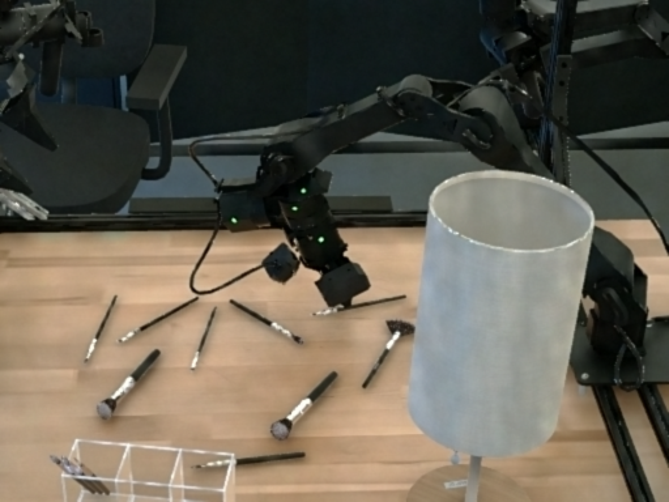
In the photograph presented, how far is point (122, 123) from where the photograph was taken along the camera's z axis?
9.863 ft

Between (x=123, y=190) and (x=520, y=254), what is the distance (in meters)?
1.726

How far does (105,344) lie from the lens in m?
1.725

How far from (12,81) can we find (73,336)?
442 millimetres

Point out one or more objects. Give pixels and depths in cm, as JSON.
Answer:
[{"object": "thick black brush", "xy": [107, 407], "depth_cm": 158.9}, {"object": "black fan brush", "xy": [399, 327], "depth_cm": 176.0}, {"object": "white lamp", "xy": [501, 226], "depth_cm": 134.1}]

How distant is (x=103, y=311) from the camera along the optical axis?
1.785 meters

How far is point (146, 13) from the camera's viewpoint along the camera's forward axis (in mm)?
2927

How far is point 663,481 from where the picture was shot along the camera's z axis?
153.3 cm

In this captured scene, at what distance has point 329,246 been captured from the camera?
1702 mm

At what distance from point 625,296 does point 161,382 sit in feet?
1.935

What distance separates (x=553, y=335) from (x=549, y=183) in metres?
0.157

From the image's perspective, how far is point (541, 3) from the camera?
6.911ft

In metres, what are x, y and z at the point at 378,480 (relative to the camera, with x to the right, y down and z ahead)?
(0.051, 0.267, 1.523)

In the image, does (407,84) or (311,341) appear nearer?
(407,84)

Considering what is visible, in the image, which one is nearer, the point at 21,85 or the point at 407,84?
the point at 21,85

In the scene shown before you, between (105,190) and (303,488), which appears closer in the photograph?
(303,488)

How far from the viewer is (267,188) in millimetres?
1632

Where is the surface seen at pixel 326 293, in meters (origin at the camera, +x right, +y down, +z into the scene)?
(-0.011, 0.054, 1.668)
